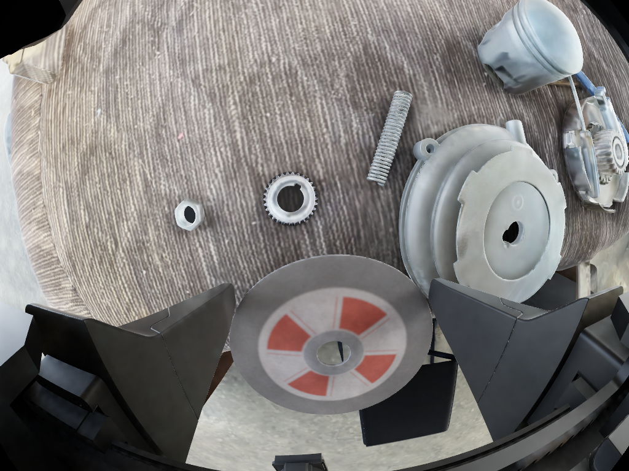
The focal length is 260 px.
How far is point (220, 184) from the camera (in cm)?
16.2
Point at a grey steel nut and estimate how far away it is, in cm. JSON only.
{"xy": [191, 219], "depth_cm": 16.7}
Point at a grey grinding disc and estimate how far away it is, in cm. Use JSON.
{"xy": [309, 314], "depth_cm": 10.7}
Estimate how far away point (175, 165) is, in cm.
16.2
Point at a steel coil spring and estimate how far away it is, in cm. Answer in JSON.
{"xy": [389, 141], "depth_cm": 14.9}
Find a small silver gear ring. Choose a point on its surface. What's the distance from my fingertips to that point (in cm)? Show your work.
Where the fingertips would meet: pixel (331, 295), depth ≈ 10.7 cm
Small silver gear ring: pixel (293, 208), depth ≈ 16.3 cm
Forward = object depth − fingertip depth = 16.3 − 10.7 = 5.6 cm
Right of the fingertips ≈ -2.1 cm
Down from the fingertips ≈ -4.2 cm
Total distance = √(forward² + right² + down²) = √(5.6² + (-2.1)² + (-4.2)²) = 7.3 cm
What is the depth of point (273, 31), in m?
0.14
